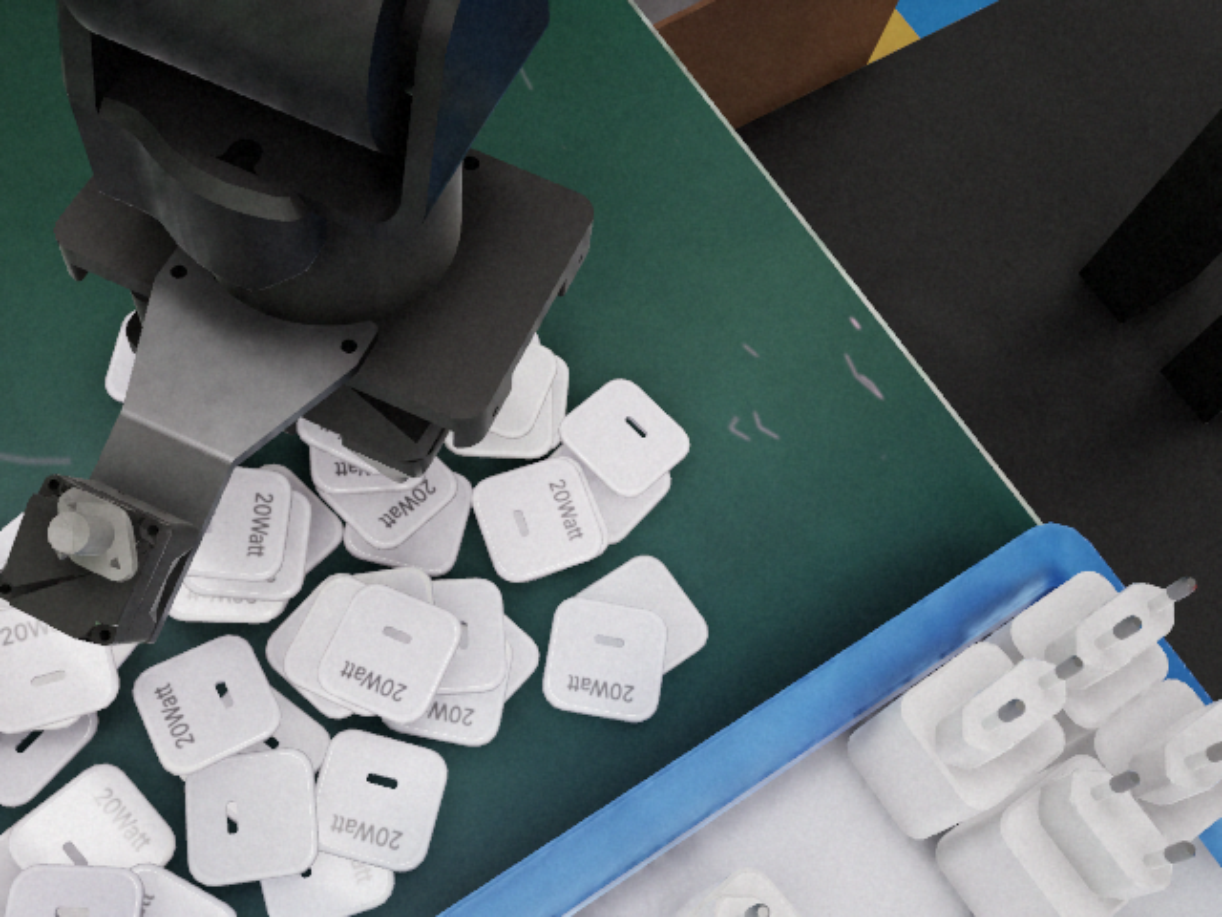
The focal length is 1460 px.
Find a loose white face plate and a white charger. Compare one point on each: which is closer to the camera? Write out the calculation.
Loose white face plate: pixel (571, 530), depth ≈ 40.8 cm
White charger: pixel (955, 768), depth ≈ 34.7 cm
Compare the depths: 34.7 < 40.8
Closer: white charger
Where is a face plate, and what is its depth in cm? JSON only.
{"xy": [634, 509], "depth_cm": 41.7}
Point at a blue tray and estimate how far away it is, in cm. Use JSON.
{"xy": [902, 652], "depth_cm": 38.1}
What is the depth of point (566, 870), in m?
0.346
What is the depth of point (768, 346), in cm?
44.7
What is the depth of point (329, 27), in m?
0.225
